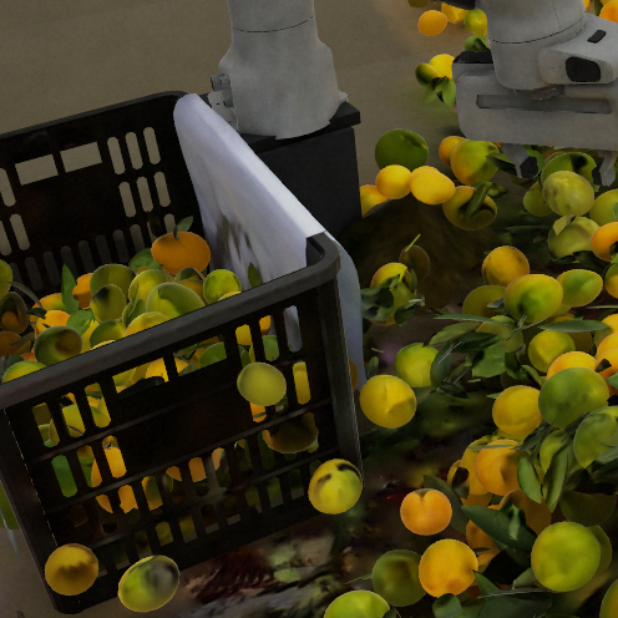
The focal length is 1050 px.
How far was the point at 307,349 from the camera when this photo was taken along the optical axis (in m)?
0.977

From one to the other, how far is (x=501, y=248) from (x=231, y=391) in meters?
0.416

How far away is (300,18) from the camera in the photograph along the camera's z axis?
132.7 cm

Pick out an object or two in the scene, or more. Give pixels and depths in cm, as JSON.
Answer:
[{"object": "citrus fruit", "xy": [588, 287], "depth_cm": 109.4}]

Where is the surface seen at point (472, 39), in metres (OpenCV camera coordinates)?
(0.282, -0.465, 1.821)

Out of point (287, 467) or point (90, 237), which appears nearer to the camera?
point (287, 467)

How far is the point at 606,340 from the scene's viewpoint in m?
0.990

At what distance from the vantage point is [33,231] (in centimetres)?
130.9

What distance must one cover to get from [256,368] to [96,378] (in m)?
0.141

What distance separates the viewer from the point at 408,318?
1.165 m

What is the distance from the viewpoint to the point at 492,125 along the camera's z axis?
1042 millimetres

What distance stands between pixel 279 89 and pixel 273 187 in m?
0.353

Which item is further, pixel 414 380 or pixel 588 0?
pixel 588 0

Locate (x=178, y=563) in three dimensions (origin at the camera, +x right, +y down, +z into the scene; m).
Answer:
(-0.129, 0.253, 1.034)

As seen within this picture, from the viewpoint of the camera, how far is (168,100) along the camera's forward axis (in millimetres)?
1297

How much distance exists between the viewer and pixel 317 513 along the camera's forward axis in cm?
107.8

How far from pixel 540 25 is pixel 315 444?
48.5 centimetres

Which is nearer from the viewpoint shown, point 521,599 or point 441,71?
point 521,599
